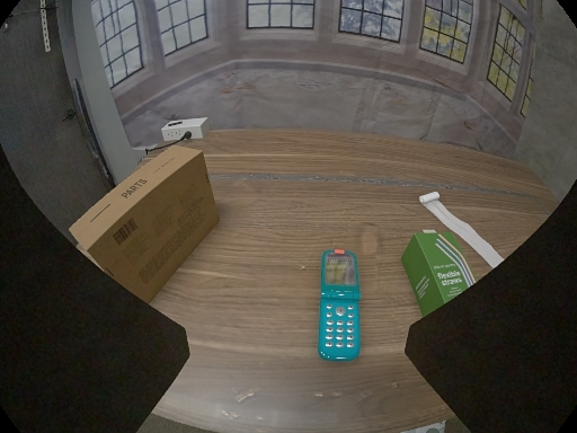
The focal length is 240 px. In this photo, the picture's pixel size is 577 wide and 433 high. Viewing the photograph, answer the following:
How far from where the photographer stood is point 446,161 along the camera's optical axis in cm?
58.2

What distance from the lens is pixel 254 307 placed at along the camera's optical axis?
293 mm

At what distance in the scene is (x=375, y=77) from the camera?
0.549 metres

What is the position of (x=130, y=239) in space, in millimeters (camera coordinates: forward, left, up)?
(234, 185, -27)

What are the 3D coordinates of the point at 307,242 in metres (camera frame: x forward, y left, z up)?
(0.372, -0.029, -0.042)

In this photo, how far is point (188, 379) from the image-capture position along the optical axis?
0.712 ft

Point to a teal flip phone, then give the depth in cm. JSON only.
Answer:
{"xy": [333, 315], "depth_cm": 26.5}

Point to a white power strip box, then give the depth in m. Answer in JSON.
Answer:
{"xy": [192, 127], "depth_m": 0.633}

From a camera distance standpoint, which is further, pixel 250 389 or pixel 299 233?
pixel 299 233

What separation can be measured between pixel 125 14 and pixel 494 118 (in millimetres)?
1248

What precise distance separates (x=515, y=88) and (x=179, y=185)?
1.052m

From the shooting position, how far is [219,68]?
569 millimetres

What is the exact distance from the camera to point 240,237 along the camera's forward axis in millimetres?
381

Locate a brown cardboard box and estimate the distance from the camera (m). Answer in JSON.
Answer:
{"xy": [154, 213], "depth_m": 0.262}

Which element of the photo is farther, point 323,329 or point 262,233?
point 262,233

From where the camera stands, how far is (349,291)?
28.3 cm

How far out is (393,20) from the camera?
0.425 metres

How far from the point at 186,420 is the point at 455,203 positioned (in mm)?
617

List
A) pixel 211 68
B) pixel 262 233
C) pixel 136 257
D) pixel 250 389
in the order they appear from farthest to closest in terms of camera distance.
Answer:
pixel 211 68 → pixel 262 233 → pixel 136 257 → pixel 250 389

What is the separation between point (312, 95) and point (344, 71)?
0.379 feet
